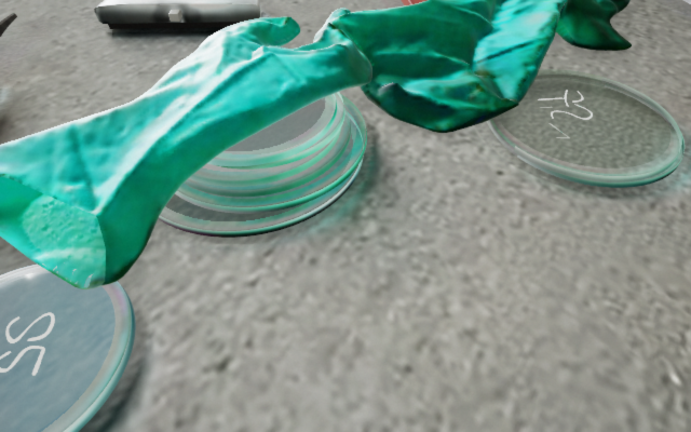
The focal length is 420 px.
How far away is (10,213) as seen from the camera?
0.756ft

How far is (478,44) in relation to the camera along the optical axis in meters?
0.328

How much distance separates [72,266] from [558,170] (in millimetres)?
264

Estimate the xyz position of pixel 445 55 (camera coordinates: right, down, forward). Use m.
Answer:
(0.072, -0.116, 0.304)

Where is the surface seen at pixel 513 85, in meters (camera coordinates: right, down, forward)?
(0.112, -0.086, 0.279)

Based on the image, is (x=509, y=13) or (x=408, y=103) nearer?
(x=408, y=103)

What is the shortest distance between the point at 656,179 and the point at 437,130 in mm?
131

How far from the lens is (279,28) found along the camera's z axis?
1.101ft

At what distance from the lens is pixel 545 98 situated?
0.293 meters

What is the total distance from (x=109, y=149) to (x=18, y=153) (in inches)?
1.57

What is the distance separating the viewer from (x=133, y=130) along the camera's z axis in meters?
0.215

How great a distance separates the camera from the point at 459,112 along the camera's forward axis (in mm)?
272

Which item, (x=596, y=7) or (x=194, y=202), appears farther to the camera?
(x=596, y=7)

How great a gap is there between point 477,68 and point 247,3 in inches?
8.51

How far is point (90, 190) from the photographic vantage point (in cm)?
19.4

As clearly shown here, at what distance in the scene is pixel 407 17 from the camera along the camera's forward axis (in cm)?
30.8

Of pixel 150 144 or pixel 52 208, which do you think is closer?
pixel 150 144
